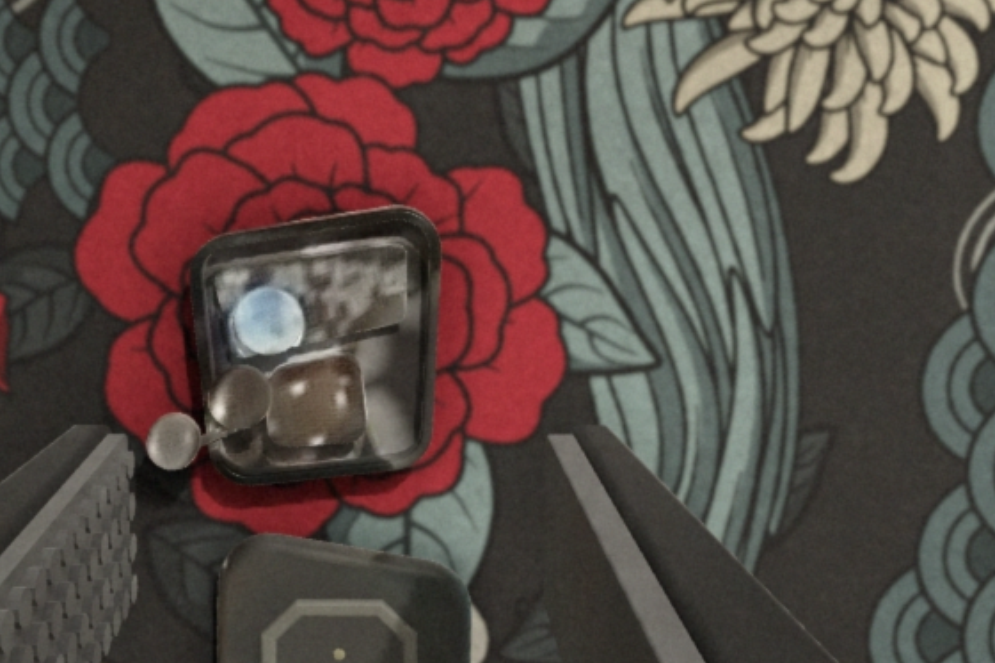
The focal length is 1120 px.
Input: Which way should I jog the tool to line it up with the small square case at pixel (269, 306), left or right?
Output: The answer is left.
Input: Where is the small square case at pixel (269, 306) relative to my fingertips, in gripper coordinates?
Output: The gripper should go 11 mm to the left, 19 mm up and 28 mm forward.
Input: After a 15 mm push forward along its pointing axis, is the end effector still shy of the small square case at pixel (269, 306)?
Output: Yes.
